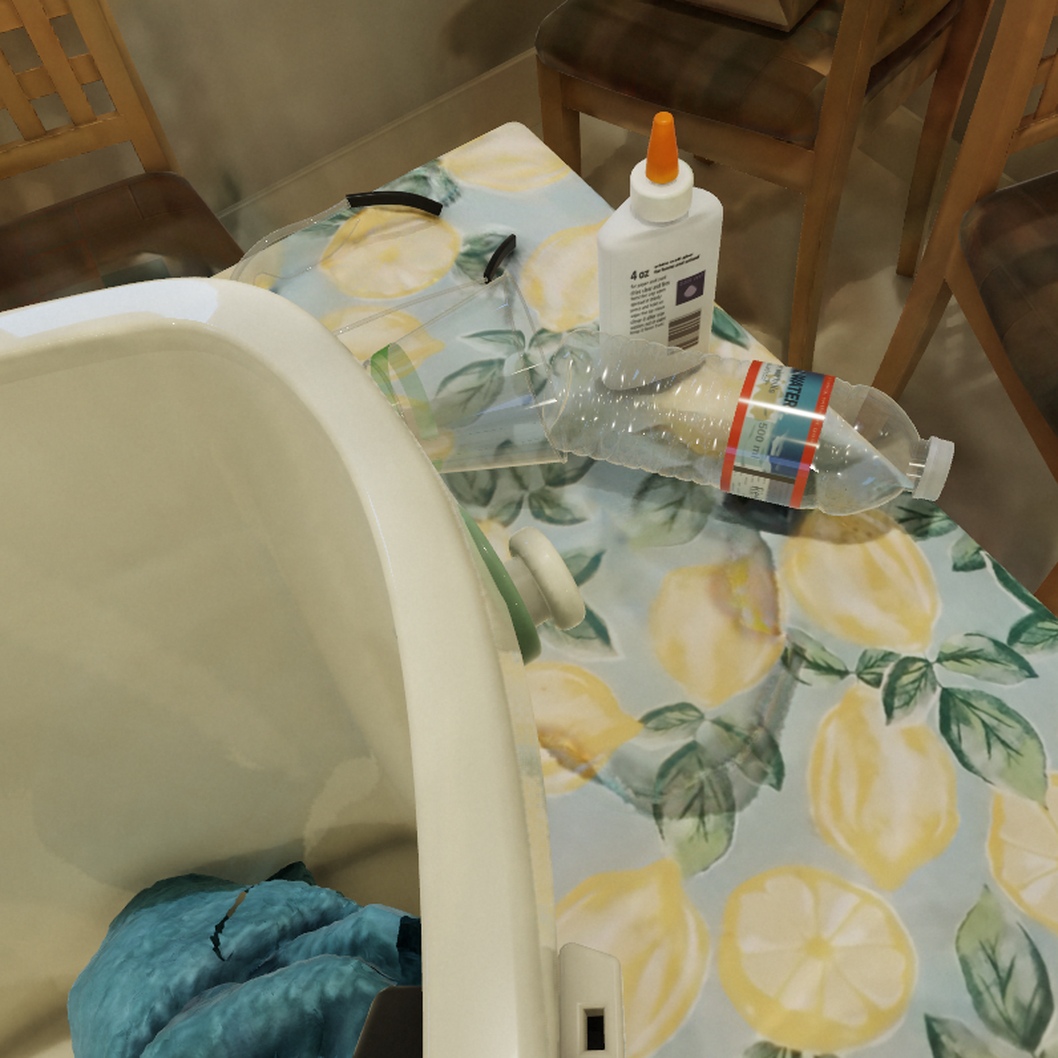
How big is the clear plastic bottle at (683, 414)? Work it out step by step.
Physical span ~ 18.3 cm
Edges: (546, 385), (924, 465)
Apparent span = sqrt((924 - 546)**2 + (465 - 385)**2) = 386 px
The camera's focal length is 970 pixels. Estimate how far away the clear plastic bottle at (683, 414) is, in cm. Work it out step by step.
Depth = focal length * physical span / apparent span = 970 * 18.3 / 386 = 46.0 cm
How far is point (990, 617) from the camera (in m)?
0.462
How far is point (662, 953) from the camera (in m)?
0.406
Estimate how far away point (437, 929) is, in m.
0.072
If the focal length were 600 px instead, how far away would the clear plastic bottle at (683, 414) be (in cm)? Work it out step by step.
Depth = focal length * physical span / apparent span = 600 * 18.3 / 386 = 28.4 cm
